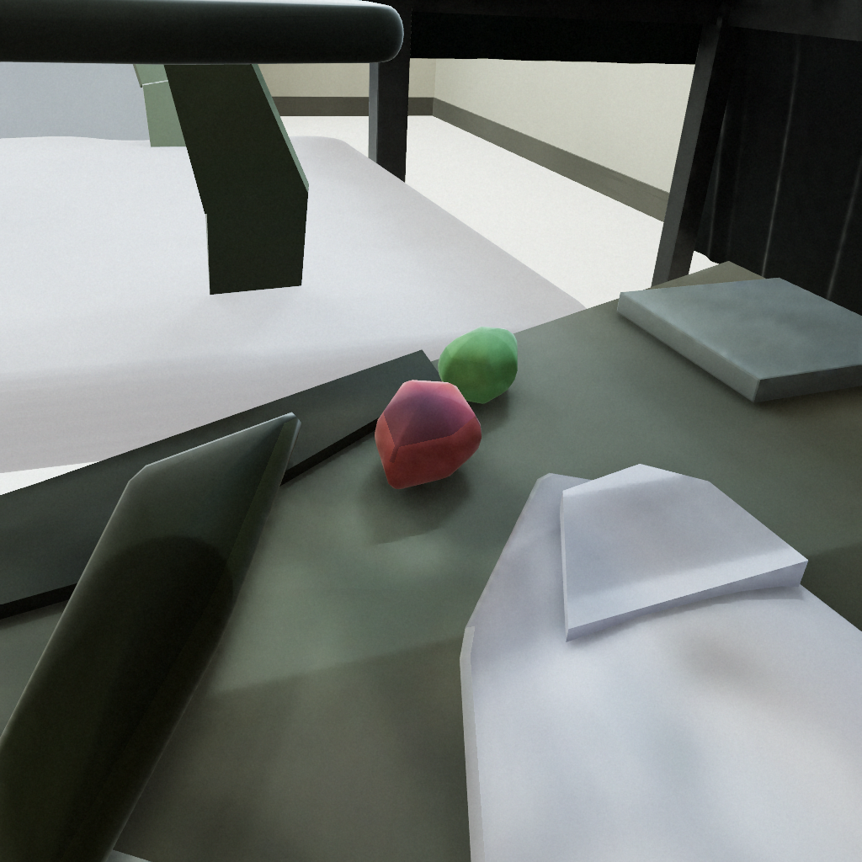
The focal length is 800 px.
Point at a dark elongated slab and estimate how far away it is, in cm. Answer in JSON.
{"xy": [96, 699], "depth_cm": 15.7}
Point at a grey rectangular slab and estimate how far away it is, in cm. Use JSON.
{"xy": [790, 333], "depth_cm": 39.0}
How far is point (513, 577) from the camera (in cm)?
21.4
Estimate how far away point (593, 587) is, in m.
0.199
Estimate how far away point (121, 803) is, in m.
0.149
